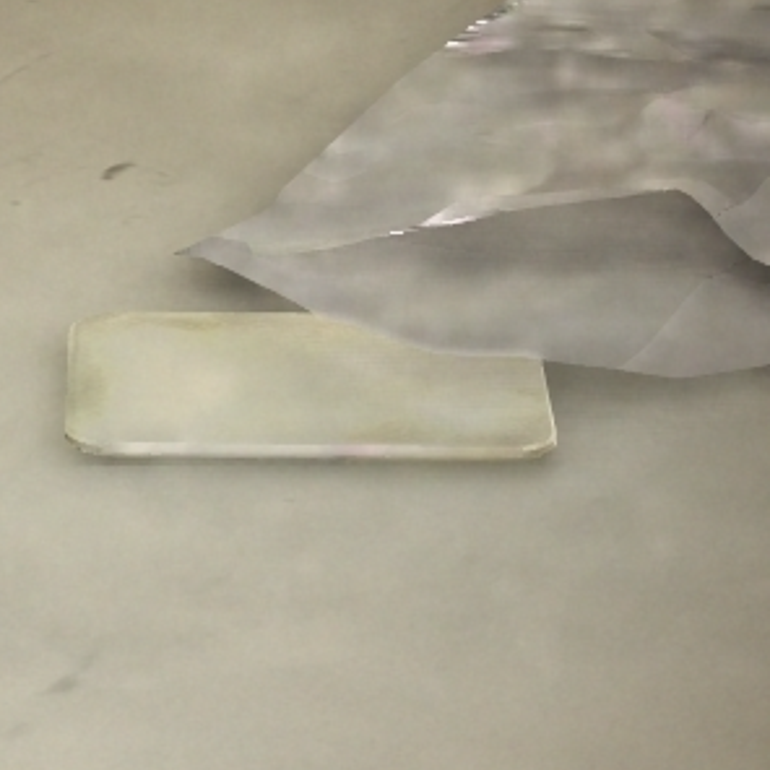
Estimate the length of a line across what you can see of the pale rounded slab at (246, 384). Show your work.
Actual size ~ 5.1 cm
Edges: (67, 383), (545, 388)
Apparent size = sqrt((545 - 67)**2 + (388 - 383)**2) = 478 px
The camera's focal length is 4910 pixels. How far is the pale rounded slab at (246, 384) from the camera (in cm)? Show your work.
Distance from the camera = focal length * actual size / apparent size = 4910 * 5.1 / 478 = 52.4 cm
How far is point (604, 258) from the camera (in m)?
0.562
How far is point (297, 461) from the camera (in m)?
0.514
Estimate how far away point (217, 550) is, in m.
0.493
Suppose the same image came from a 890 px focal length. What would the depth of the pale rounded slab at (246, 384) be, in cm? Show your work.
Distance from the camera = focal length * actual size / apparent size = 890 * 5.1 / 478 = 9.5 cm
